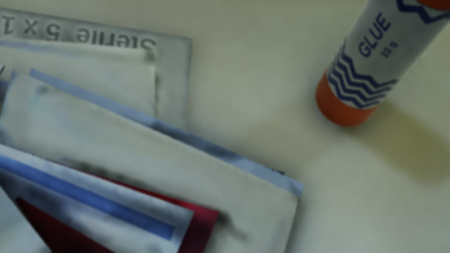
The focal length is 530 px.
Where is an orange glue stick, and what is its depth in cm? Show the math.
Position in the image: (388, 48)
Edges: (352, 26), (407, 72)
Size in pixels = √((407 - 352)² + (72 - 26)²) = 72 px
True size ≈ 2.6 cm
Depth = focal length · true size / size in pixels = 530 · 2.6 / 72 = 19.1 cm
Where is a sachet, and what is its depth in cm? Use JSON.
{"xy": [170, 99], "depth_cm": 21.1}
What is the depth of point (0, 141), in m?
0.181
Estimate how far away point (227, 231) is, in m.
0.191
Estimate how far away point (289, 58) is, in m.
0.233
